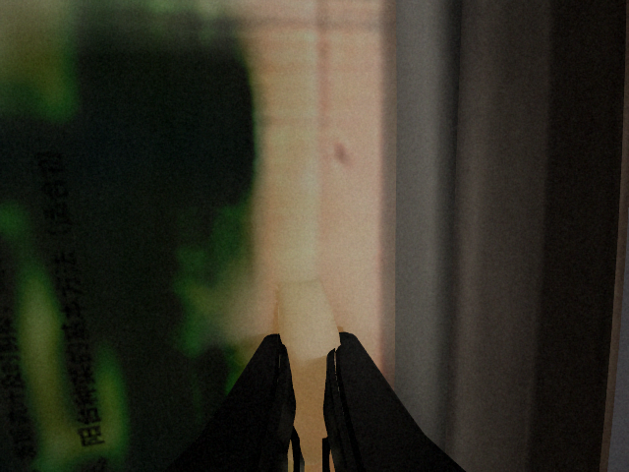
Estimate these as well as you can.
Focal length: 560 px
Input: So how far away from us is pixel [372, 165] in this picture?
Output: 3.7 inches
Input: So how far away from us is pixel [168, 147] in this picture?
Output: 3.4 inches
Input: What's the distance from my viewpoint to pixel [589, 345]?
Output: 2.9 inches
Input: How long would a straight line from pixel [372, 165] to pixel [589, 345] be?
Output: 1.7 inches
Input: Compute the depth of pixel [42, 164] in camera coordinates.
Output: 3.2 inches
